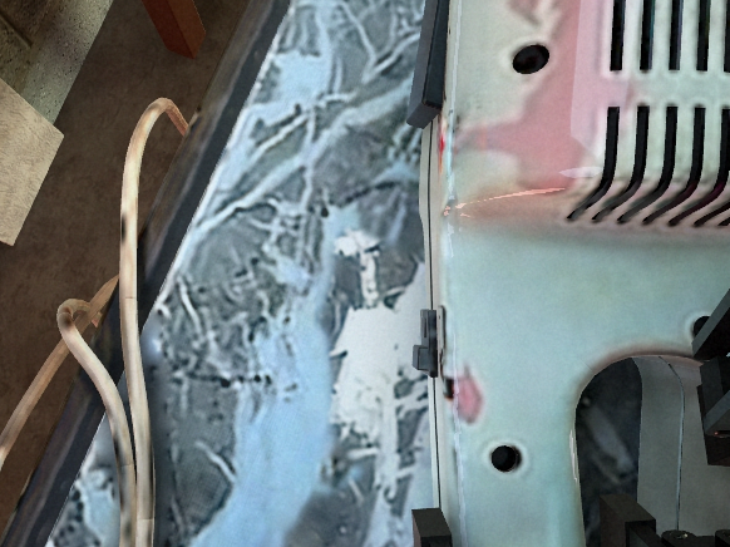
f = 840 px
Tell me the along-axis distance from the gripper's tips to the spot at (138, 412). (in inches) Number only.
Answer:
2.2
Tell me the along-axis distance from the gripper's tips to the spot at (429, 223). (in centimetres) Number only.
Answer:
2.0
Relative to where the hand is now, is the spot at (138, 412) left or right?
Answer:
left
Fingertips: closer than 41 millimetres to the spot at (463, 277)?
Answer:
No.
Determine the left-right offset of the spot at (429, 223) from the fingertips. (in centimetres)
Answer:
left 2.0
